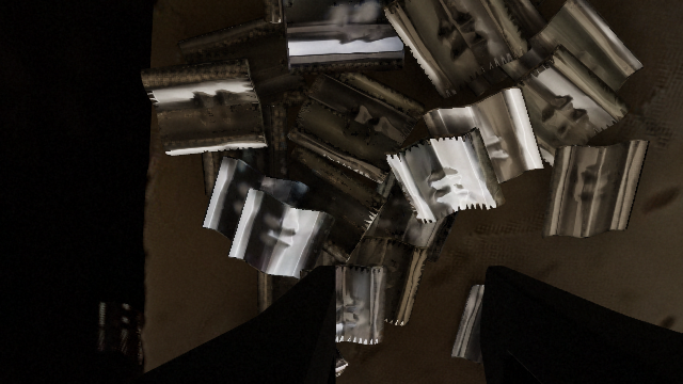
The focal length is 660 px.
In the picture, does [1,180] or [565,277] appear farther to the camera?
[1,180]

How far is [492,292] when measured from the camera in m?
0.10

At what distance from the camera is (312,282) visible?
8.7 cm

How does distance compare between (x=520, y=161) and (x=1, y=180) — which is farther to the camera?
(x=1, y=180)

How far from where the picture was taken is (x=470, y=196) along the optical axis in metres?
0.11

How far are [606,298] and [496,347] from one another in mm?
37

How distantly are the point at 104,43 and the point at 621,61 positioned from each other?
97 millimetres

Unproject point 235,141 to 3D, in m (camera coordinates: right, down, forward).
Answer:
(-0.017, -0.008, 0.106)

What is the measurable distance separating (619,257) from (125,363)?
0.13 m

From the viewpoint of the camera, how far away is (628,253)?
117mm

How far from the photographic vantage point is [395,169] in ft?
0.34

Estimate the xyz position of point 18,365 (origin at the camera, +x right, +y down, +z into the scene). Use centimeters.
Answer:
(-8.7, 4.7, 17.8)

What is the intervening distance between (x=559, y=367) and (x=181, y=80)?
0.222 feet

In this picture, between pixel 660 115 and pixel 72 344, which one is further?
pixel 72 344

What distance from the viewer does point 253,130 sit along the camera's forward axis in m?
0.10

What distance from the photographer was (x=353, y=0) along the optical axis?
0.10 m

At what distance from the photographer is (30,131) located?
145 millimetres
